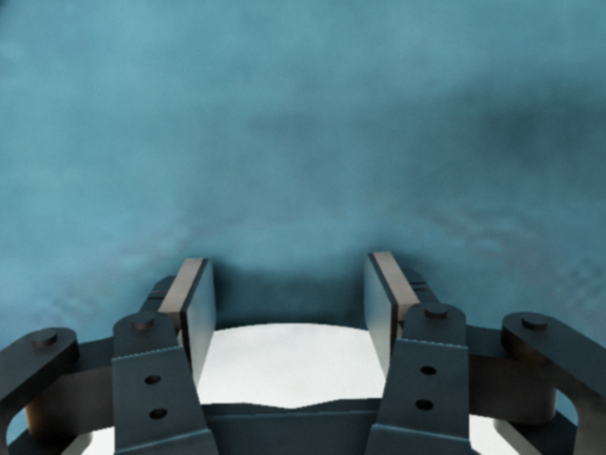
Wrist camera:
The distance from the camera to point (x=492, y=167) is 15.1 centimetres.
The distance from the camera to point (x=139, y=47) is 13.8 centimetres.
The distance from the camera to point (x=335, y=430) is 8.1 centimetres.
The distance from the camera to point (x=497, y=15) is 13.9 centimetres.
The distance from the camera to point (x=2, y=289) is 15.6 centimetres.
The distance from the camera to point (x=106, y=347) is 11.3 centimetres.
